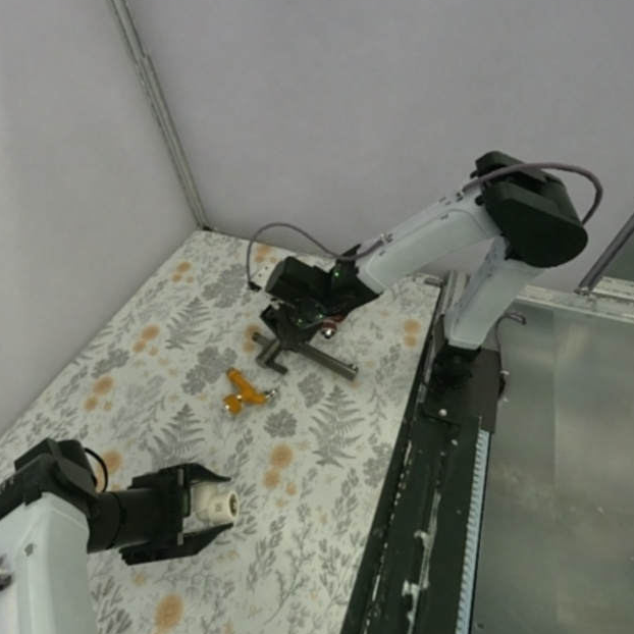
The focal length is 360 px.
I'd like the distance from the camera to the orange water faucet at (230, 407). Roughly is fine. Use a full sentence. The camera is separated from the orange water faucet at (230, 407) by 66 centimetres.
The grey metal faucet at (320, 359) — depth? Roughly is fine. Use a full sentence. In this image, the depth of the grey metal faucet at (320, 359) is roughly 73 centimetres.
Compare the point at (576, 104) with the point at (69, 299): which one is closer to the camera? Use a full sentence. In this photo, of the point at (576, 104) and the point at (69, 299), the one closer to the camera is the point at (576, 104).
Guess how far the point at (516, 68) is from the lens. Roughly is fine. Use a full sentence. From the viewpoint of this photo, the point at (516, 68) is 56 centimetres away.
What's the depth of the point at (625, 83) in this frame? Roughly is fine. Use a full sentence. The camera sees the point at (625, 83) at a depth of 53 centimetres.
